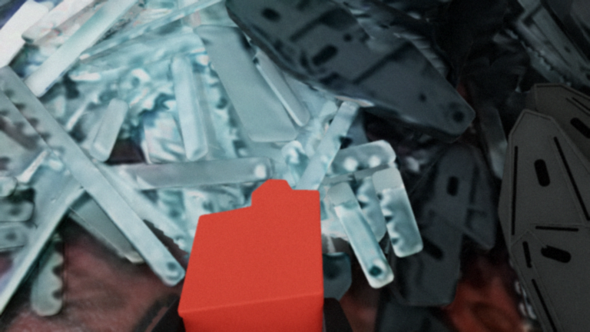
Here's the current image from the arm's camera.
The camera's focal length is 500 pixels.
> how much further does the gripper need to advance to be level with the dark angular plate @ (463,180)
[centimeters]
Approximately 10.8 centimeters
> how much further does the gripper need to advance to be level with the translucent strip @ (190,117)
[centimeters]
Approximately 13.4 centimeters
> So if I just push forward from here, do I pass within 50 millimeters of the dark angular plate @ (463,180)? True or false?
False
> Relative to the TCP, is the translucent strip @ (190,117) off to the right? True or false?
False
